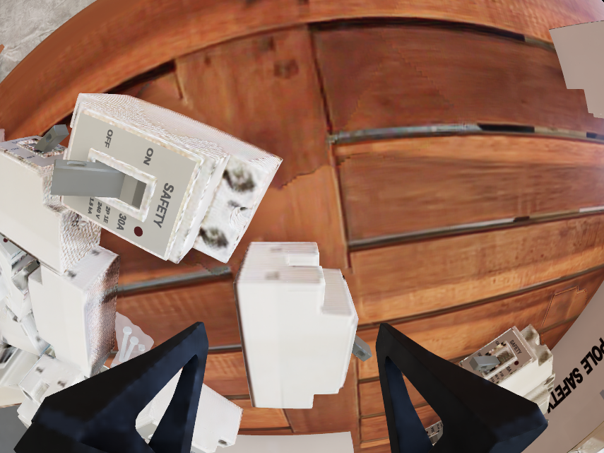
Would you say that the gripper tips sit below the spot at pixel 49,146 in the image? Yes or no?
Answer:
Yes.
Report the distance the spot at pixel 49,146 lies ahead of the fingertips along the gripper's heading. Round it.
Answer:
0.01 m.
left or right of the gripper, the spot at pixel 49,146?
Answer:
Left.
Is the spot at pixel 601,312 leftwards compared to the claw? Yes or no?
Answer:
No
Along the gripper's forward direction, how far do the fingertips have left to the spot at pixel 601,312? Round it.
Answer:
0.01 m more.
